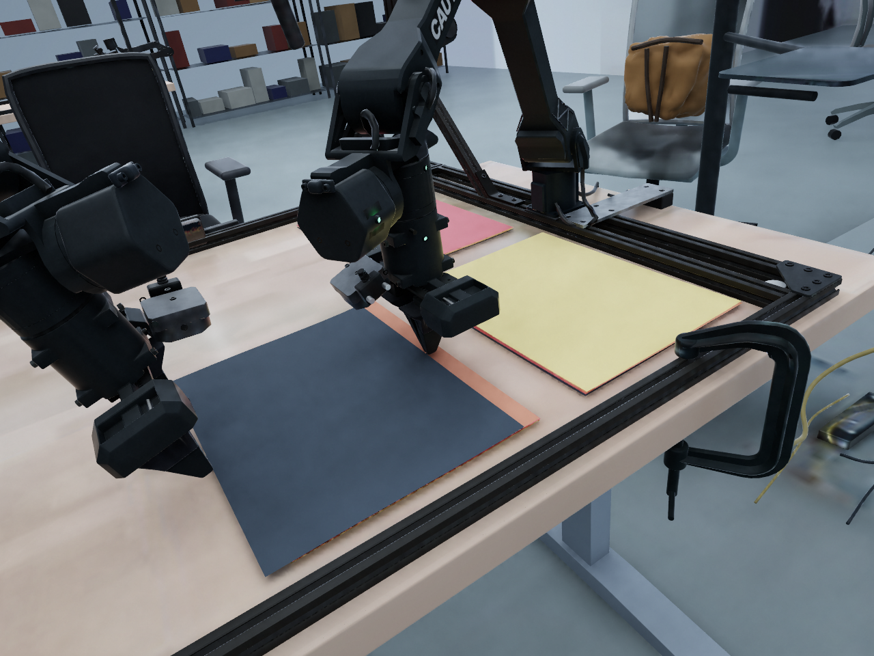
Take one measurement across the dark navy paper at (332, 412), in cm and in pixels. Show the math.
Real size ≈ 22.8 cm
Edge pixels: (217, 479), (430, 357)
Apparent size = √((430 - 217)² + (479 - 357)²) = 245 px
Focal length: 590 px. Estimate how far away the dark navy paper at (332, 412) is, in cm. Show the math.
Depth = focal length × real size / apparent size = 590 × 22.8 / 245 = 54.9 cm
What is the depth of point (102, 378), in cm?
41.0
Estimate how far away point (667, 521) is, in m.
1.37
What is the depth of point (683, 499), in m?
1.42
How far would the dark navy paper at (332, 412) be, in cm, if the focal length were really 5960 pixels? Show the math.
Depth = focal length × real size / apparent size = 5960 × 22.8 / 245 = 554.6 cm
